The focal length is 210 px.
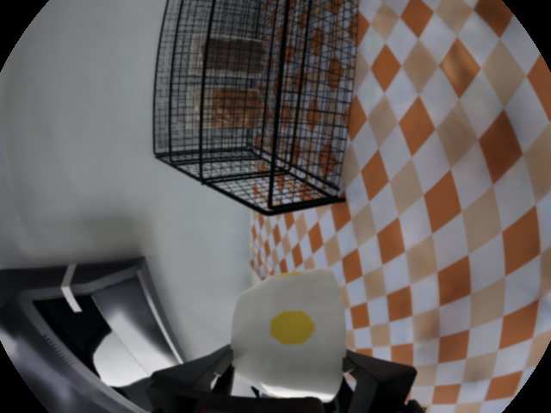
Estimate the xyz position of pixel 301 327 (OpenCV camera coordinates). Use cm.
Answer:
(1.5, 6.8, 10.5)

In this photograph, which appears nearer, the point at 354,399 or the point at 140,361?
the point at 354,399

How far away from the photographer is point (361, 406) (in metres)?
0.063

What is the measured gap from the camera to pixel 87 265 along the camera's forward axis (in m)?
0.351

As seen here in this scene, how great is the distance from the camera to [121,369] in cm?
40.1

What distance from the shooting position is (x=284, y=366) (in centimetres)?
9.6

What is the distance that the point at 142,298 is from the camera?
1.357 feet

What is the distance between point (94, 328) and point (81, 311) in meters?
0.064

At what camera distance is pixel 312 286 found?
0.421 feet

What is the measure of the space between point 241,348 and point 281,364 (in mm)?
29

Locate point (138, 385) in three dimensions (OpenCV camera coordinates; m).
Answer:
(-0.500, 0.650, 0.452)

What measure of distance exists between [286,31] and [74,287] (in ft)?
1.875

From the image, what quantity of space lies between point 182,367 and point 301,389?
73mm

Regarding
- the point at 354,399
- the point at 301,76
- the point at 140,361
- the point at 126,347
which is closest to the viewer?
the point at 354,399

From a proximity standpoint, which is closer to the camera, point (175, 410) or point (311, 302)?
point (175, 410)

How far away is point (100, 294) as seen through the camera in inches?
12.89

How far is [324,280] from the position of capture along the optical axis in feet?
0.434
